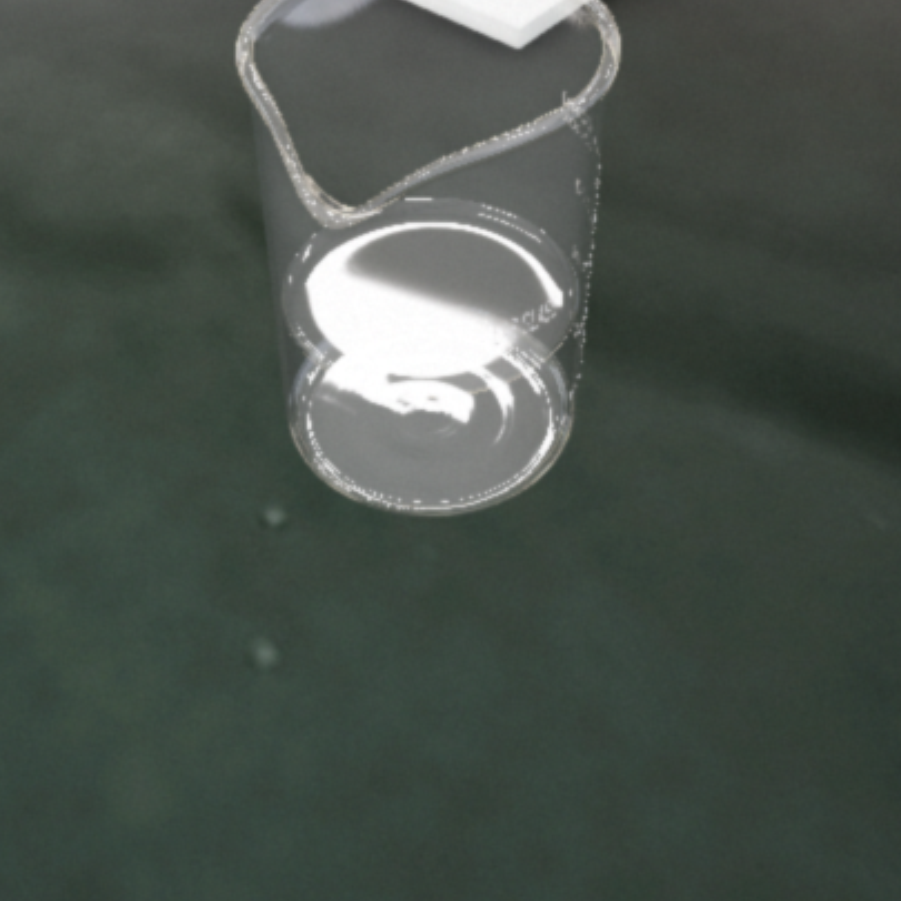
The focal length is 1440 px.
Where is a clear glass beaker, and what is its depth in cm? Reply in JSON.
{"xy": [419, 121], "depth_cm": 30.7}
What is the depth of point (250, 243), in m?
0.375
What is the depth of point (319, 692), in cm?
27.8
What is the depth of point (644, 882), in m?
0.247
